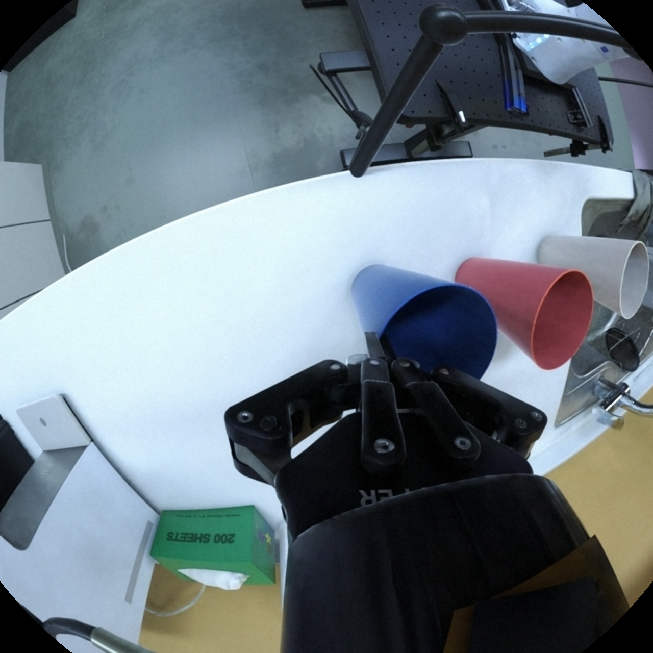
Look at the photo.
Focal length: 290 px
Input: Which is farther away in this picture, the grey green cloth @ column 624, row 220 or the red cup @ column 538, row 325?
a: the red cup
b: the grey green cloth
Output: b
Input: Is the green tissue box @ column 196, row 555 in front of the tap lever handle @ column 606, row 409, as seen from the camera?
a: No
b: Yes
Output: b
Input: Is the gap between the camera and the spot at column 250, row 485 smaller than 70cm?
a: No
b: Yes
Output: b
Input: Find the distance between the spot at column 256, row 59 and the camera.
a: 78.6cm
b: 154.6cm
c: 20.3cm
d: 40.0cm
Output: a
